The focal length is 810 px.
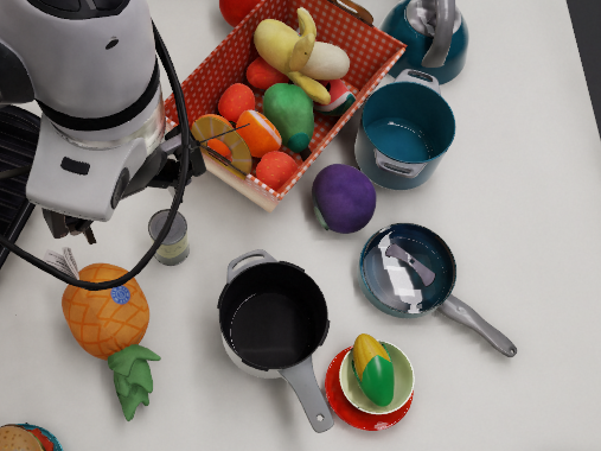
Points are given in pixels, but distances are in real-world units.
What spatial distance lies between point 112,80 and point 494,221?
61.2 cm

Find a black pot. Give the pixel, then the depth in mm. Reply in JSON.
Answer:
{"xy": [281, 303], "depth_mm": 923}

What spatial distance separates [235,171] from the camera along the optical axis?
0.896m

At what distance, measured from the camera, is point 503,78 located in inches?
43.39

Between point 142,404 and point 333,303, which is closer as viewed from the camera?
point 142,404

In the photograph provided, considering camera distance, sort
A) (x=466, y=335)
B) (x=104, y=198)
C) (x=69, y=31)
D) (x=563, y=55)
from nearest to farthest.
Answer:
(x=69, y=31), (x=104, y=198), (x=466, y=335), (x=563, y=55)

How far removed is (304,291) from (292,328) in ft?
0.159

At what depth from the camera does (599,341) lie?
3.121ft

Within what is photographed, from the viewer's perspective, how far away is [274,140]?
0.958 metres

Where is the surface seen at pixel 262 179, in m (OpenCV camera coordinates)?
(-0.044, -0.053, 0.950)

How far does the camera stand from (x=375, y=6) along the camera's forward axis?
1135mm

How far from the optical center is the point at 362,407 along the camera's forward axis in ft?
2.849

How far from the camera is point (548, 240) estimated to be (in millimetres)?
1003

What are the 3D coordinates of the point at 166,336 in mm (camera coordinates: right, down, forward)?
(-150, 125, 907)

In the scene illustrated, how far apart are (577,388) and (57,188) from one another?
636 millimetres

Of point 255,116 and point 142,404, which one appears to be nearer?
point 142,404

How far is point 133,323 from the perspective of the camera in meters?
0.848

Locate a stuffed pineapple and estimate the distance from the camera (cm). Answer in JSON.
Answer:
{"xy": [125, 321], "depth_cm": 83.9}

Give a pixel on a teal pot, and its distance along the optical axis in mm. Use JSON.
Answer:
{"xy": [395, 154], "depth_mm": 1034}

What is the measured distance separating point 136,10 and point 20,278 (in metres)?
0.507
